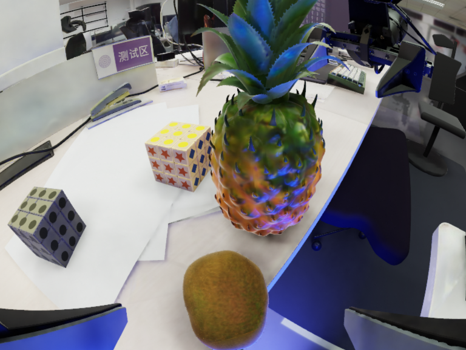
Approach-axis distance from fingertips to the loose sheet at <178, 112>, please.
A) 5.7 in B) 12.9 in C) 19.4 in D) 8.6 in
B
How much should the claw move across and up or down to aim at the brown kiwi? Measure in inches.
Right by 0.1 in; up by 0.1 in
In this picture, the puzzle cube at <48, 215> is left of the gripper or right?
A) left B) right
A
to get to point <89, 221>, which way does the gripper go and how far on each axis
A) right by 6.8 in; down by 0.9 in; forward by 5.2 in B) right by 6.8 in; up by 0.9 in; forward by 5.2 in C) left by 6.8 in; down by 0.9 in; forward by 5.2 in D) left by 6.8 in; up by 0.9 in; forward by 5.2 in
D
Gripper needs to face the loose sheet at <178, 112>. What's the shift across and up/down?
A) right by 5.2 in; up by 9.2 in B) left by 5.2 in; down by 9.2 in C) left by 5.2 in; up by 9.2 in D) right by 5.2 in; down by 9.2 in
C
